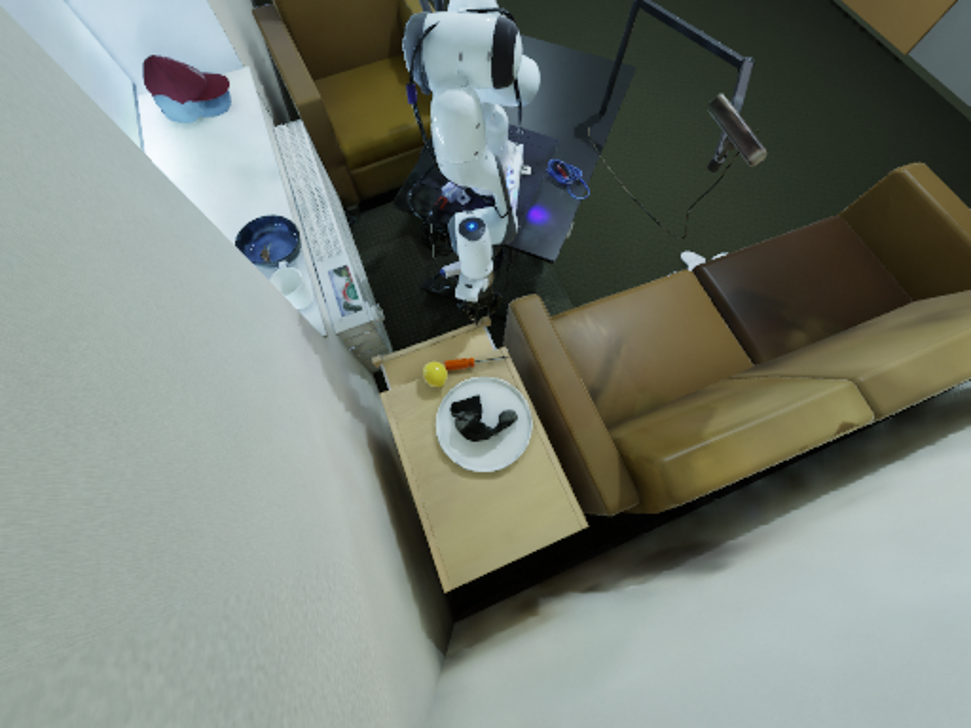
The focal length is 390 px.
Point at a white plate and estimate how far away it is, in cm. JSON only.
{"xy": [501, 450], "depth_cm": 105.6}
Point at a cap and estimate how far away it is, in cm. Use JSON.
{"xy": [207, 107], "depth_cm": 142.0}
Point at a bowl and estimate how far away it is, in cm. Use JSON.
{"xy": [253, 237], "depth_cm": 121.5}
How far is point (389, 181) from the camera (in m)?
2.110
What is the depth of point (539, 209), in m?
1.341
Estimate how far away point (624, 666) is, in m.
0.683
